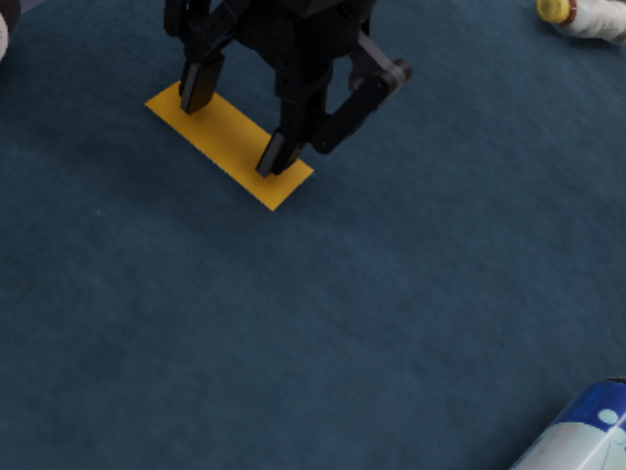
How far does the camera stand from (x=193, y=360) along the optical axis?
0.253m

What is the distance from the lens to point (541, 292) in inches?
14.53

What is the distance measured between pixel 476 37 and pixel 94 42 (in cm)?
37.9

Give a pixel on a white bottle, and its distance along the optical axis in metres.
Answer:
[611,25], 0.661 metres

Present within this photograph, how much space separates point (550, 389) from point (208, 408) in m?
0.213

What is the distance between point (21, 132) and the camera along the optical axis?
0.287 metres

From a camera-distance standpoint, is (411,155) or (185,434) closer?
(185,434)

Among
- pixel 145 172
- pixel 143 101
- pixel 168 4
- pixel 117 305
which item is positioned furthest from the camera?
pixel 143 101

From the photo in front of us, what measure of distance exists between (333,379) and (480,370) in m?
0.094

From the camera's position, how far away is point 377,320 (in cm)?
30.4

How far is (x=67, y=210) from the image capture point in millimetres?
272

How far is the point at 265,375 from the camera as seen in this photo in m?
0.262

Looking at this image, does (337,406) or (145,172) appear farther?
(145,172)

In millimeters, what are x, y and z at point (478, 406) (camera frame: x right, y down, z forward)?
(93, 94, 297)

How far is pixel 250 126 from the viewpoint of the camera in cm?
34.8

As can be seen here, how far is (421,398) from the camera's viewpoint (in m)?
0.287

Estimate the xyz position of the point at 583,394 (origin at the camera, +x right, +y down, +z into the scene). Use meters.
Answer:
(0.150, 0.086, 0.282)

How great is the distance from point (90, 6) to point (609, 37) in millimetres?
666
